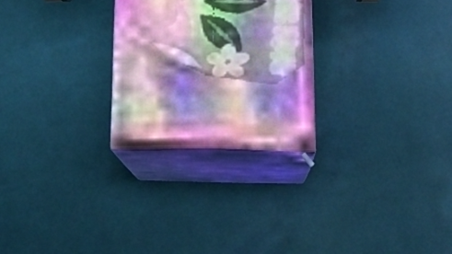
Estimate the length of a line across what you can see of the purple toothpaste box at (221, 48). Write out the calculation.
Actual span: about 5.4 cm
Edges: (113, 48), (312, 48)
Apparent span = 312 - 113 = 199 px
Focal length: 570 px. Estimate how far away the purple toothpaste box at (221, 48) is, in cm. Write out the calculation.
Depth = focal length * actual span / apparent span = 570 * 5.4 / 199 = 15.5 cm
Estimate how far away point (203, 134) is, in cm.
14.9
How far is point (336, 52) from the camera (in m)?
0.198
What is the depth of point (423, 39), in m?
0.200
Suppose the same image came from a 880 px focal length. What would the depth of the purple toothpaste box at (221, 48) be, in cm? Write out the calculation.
Depth = focal length * actual span / apparent span = 880 * 5.4 / 199 = 23.9 cm
